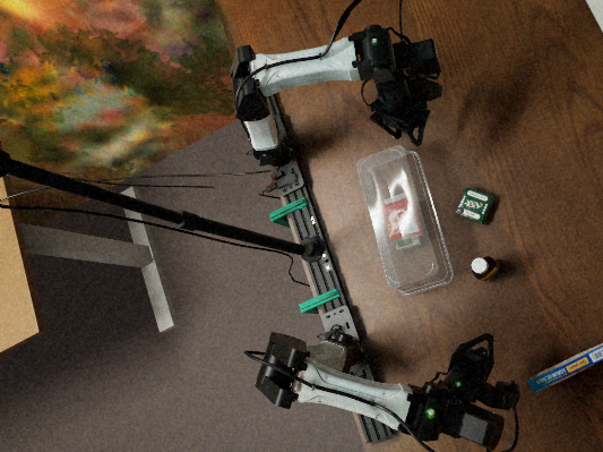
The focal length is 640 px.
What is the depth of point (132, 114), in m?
2.272
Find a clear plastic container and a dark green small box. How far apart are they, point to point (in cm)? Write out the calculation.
Clear plastic container: pixel (393, 178), depth: about 136.1 cm
Dark green small box: pixel (472, 210), depth: about 136.6 cm
Offset in the image plane: about 18.3 cm
Depth offset = 136.6 - 136.1 = 0.5 cm
Total distance = sqrt(offset in the image plane^2 + depth offset^2) = sqrt(18.3^2 + 0.5^2) = 18.3 cm
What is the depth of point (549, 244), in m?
1.325
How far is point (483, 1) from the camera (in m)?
1.455
